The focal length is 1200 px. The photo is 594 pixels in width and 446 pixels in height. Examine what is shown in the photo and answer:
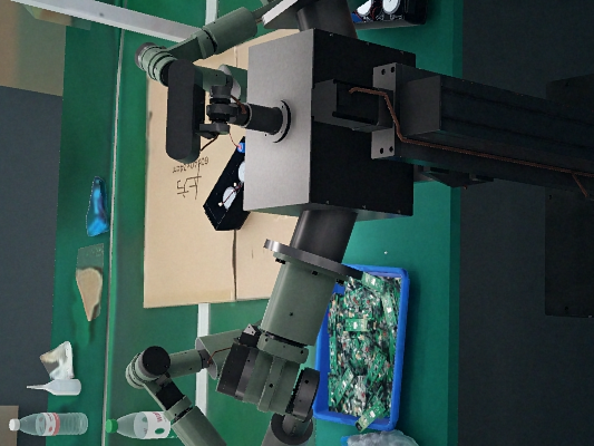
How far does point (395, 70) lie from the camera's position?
1786mm

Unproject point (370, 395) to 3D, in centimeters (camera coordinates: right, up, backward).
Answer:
(15.2, -35.7, -249.3)

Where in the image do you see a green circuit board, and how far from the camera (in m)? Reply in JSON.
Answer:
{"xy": [390, 322], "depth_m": 2.455}

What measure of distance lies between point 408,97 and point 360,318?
0.856 metres

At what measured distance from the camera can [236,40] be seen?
2345 millimetres

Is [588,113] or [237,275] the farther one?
[237,275]

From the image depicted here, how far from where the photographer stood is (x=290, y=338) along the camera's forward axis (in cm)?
190.2

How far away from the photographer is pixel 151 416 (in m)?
2.915

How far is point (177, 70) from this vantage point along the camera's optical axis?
6.011 ft

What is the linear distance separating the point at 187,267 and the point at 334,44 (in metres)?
1.280

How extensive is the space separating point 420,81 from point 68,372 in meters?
1.983

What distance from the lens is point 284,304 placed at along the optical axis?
1.909 m

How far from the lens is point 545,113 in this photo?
6.230ft

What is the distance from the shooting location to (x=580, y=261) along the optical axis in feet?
8.601

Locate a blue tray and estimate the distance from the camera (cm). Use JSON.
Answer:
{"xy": [386, 422], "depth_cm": 245.3}

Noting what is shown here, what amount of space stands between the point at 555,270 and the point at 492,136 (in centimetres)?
95.0

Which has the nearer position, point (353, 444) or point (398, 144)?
point (398, 144)

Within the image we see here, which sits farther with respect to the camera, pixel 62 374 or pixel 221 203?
pixel 62 374

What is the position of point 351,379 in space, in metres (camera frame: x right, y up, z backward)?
(0.115, -0.329, -2.529)
